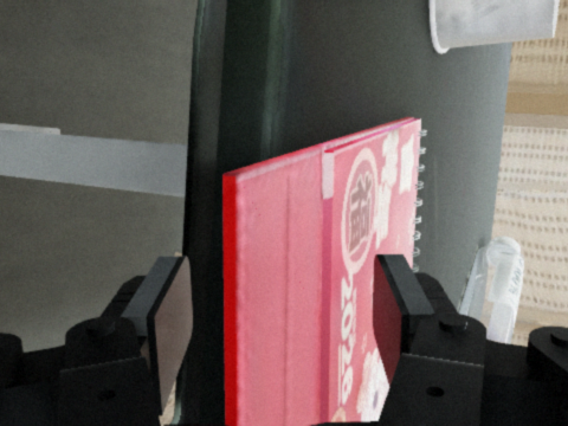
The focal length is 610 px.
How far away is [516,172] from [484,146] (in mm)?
572

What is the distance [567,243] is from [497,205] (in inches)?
5.75

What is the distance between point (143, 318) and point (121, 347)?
0.045 feet

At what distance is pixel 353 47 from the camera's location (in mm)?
263

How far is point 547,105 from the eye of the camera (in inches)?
46.94

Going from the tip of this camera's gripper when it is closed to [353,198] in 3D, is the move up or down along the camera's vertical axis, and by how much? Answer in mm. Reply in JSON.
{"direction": "up", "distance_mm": 27}

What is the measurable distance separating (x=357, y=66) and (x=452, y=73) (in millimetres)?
222

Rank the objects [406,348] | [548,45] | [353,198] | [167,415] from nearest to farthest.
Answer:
[406,348] < [353,198] < [167,415] < [548,45]

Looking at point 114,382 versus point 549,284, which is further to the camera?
point 549,284

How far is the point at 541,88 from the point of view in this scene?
1.200m

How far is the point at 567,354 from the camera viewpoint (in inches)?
3.95

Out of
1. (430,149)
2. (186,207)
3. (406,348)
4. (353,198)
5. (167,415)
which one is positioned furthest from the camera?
(167,415)

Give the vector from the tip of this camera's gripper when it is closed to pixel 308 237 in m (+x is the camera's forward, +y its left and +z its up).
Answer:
(0.075, -0.010, 0.012)

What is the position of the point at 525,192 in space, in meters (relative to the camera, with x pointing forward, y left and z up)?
(1.183, -0.472, 0.040)

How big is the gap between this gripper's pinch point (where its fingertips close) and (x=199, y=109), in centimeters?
7.9

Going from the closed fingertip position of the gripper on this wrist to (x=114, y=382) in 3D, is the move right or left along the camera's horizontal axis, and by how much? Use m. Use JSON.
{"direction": "left", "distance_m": 0.023}

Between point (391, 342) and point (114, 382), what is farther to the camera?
point (391, 342)

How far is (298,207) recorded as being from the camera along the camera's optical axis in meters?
0.217

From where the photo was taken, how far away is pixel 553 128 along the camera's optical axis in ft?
3.889

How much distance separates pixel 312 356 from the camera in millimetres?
246

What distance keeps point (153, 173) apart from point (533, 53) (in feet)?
2.996

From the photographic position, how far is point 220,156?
0.702 ft

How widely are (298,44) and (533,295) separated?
41.78 inches

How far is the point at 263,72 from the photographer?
8.08 inches

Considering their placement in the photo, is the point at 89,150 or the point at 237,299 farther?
the point at 89,150

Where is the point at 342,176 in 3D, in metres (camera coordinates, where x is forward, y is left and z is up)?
(0.242, -0.023, 0.014)

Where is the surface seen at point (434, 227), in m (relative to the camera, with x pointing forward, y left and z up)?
(0.470, -0.116, -0.011)
